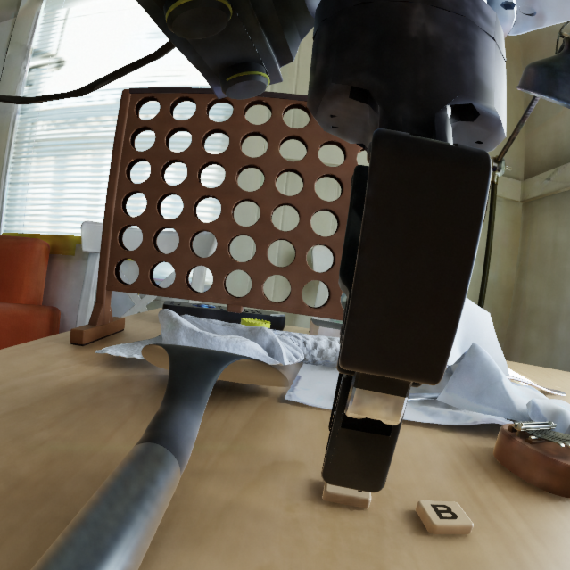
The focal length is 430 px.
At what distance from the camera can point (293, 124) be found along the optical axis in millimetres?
1362

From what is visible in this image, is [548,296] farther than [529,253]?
No

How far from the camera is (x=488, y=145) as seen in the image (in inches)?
5.67

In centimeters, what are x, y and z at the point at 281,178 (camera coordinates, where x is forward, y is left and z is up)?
(137.0, 0.6, 34.1)

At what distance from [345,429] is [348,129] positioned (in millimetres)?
111

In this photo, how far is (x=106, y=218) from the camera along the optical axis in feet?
1.232

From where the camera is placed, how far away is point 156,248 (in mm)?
389

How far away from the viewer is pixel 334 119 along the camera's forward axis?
15.4 centimetres

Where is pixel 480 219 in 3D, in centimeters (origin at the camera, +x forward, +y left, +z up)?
(8.8, -4.2, 1.5)

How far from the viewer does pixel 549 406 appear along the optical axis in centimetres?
26.4

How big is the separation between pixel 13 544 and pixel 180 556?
0.161 ft

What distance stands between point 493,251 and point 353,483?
55.18 inches

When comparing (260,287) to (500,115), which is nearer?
(500,115)

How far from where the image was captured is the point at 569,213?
1.027 m

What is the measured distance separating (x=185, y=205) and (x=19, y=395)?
8.91 inches

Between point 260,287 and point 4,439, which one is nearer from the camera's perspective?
point 4,439

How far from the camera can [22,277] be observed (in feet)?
3.979
